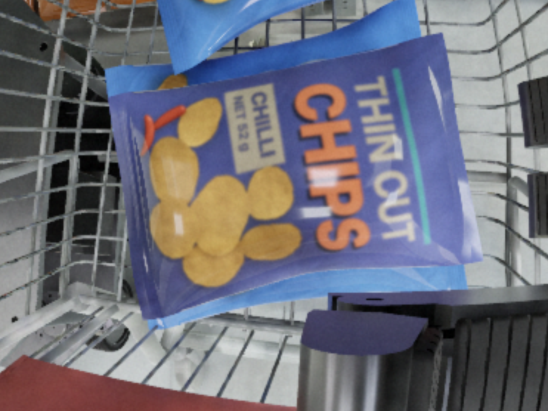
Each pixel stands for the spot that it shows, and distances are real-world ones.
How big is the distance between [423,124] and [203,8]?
0.521 ft

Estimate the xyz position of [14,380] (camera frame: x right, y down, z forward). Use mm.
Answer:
(-143, 101, 228)

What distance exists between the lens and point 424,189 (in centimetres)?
23.9

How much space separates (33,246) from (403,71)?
293 millimetres

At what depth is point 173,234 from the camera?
10.25 inches

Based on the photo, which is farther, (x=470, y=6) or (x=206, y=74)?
(x=470, y=6)

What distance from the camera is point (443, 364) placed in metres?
0.07

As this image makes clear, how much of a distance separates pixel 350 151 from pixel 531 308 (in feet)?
0.56

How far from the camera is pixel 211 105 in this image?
0.836 ft

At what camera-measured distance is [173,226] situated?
25.9 cm

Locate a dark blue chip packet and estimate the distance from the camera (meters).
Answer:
(234, 176), 0.248 meters

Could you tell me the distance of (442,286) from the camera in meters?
0.30

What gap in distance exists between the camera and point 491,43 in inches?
32.04

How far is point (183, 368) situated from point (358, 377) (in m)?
0.74

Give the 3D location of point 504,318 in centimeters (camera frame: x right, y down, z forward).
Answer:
(3.6, 1.7, 6.7)

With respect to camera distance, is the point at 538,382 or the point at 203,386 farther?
the point at 203,386

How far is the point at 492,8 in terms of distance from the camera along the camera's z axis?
0.32 m

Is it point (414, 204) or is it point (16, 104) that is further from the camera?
point (16, 104)
